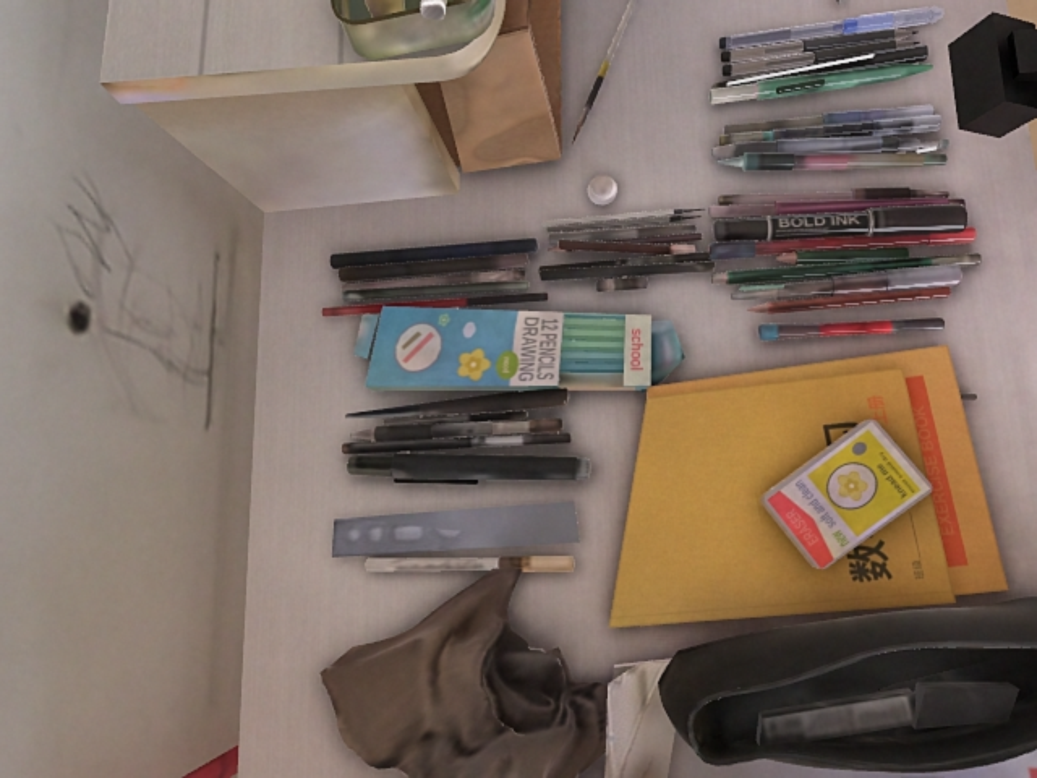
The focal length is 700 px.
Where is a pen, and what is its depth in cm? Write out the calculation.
Pixel: (773, 334)
Edge pixels: (757, 332), (944, 325)
Apparent size = √((944 - 757)² + (332 - 325)²) = 187 px
Actual size ≈ 10.8 cm
Depth = focal length · actual size / apparent size = 700 · 10.8 / 187 = 40.4 cm
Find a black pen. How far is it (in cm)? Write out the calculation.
Pixel: (439, 443)
Edge pixels: (342, 448), (571, 438)
Apparent size = √((571 - 342)² + (448 - 438)²) = 229 px
Actual size ≈ 15.0 cm
Depth = focal length · actual size / apparent size = 700 · 15.0 / 229 = 45.9 cm
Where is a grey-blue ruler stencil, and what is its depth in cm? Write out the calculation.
Pixel: (477, 535)
Edge pixels: (334, 537), (576, 521)
Apparent size = √((576 - 334)² + (537 - 521)²) = 243 px
Actual size ≈ 15.7 cm
Depth = focal length · actual size / apparent size = 700 · 15.7 / 243 = 45.2 cm
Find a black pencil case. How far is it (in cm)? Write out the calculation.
Pixel: (794, 689)
Edge pixels: (844, 617), (861, 771)
Apparent size = √((861 - 844)² + (771 - 617)²) = 155 px
Actual size ≈ 7.2 cm
Depth = focal length · actual size / apparent size = 700 · 7.2 / 155 = 32.5 cm
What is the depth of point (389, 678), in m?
0.402
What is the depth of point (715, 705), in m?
0.362
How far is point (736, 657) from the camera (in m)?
0.366
